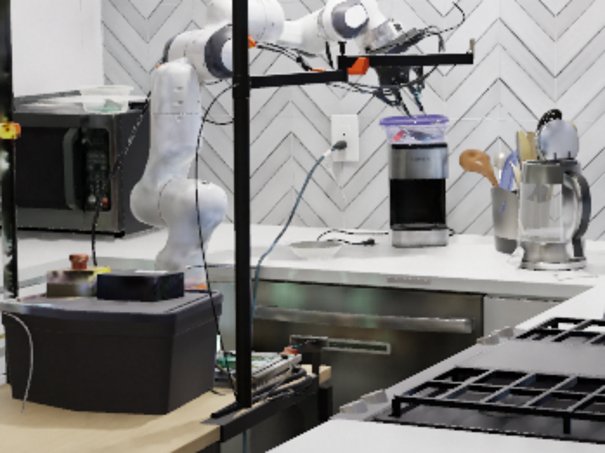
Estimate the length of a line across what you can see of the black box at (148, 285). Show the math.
Actual size ~ 17.8 cm
Opposite edges: (97, 285), (185, 285)
Size in the image = 185 - 97 = 88 px
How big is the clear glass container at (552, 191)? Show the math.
Actual size ~ 31.7 cm
Opposite edges: (551, 262), (560, 119)
Size in the image = sqrt((560 - 551)**2 + (262 - 119)**2) = 143 px
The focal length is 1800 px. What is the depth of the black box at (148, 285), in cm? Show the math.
Depth = focal length * actual size / size in the image = 1800 * 17.8 / 88 = 364.1 cm
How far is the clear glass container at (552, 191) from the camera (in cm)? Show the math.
Depth = focal length * actual size / size in the image = 1800 * 31.7 / 143 = 399.0 cm
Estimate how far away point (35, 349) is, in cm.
357.6
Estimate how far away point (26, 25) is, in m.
4.731
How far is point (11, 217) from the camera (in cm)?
377.7
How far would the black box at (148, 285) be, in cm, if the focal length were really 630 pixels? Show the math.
Depth = focal length * actual size / size in the image = 630 * 17.8 / 88 = 127.4 cm
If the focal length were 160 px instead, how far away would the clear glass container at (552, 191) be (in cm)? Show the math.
Depth = focal length * actual size / size in the image = 160 * 31.7 / 143 = 35.5 cm
